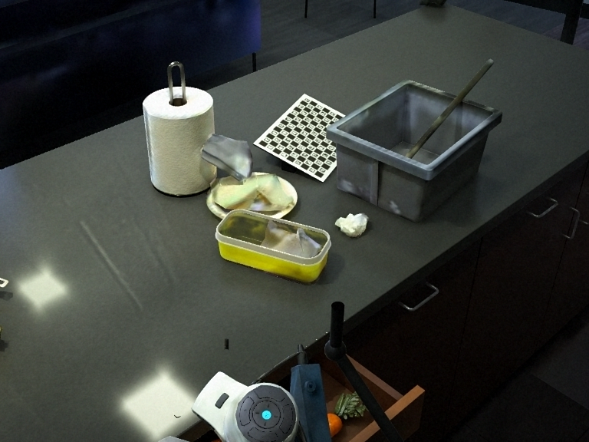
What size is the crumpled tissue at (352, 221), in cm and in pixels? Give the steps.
Physical span ≈ 5.0 cm
Endpoints: (347, 216), (362, 232)
Apparent span = √((362 - 347)² + (232 - 216)²) = 22 px
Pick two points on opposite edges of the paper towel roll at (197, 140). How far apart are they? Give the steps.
Physical span ≈ 24.1 cm
Endpoints: (191, 87), (204, 190)
Apparent span = √((204 - 191)² + (190 - 87)²) = 104 px
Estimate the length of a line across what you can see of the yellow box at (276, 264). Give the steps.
Physical span ≈ 21.5 cm
Endpoints: (224, 259), (325, 269)
Apparent span = √((325 - 224)² + (269 - 259)²) = 101 px
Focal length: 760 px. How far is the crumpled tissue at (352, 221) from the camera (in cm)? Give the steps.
Distance from the camera = focal length · physical span / apparent span = 760 · 5.0 / 22 = 172.7 cm
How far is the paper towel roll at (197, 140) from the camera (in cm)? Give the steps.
Distance from the camera = focal length · physical span / apparent span = 760 · 24.1 / 104 = 176.1 cm
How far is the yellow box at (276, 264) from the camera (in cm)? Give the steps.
Distance from the camera = focal length · physical span / apparent span = 760 · 21.5 / 101 = 161.8 cm
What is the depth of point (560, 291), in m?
2.426
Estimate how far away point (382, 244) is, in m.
1.649
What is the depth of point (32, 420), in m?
1.257
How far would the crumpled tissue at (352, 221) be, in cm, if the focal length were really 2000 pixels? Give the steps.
Distance from the camera = focal length · physical span / apparent span = 2000 · 5.0 / 22 = 454.5 cm
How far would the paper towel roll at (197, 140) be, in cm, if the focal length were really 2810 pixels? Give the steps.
Distance from the camera = focal length · physical span / apparent span = 2810 · 24.1 / 104 = 651.2 cm
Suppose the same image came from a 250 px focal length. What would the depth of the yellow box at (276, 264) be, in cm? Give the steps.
Distance from the camera = focal length · physical span / apparent span = 250 · 21.5 / 101 = 53.2 cm
